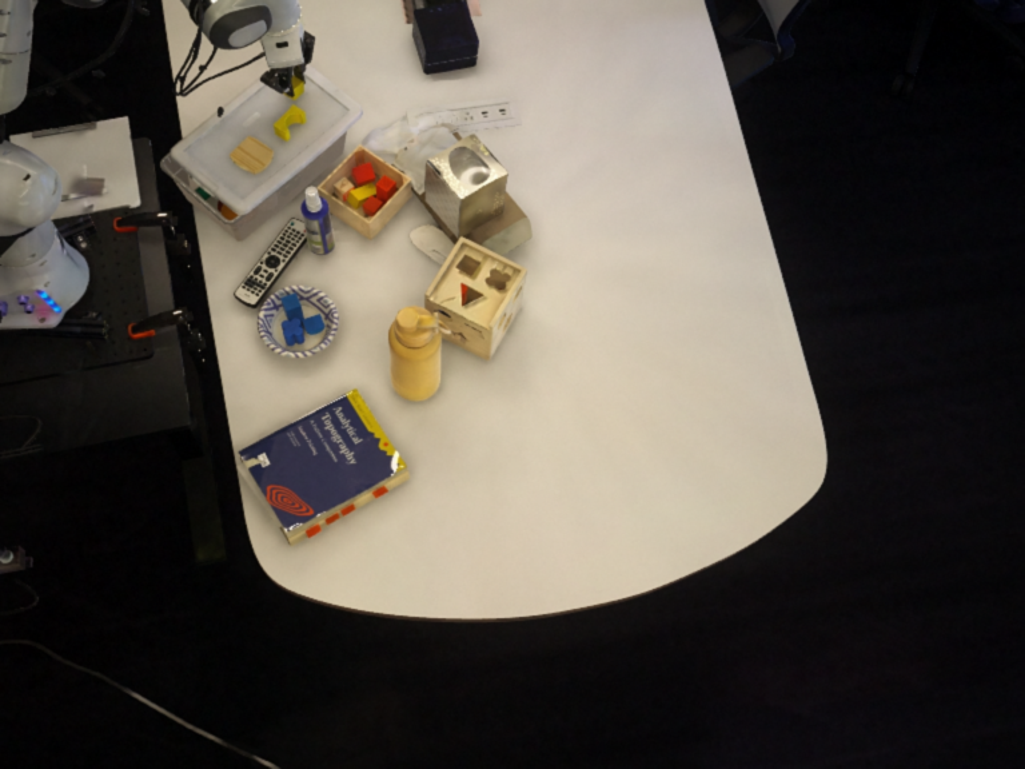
For the book at pixel (304, 470), the width is 0.8ft.
Taking depth into account, the silver tissue box at pixel (451, 186) and the yellow water bottle at pixel (425, 365) are 1.2ft apart.
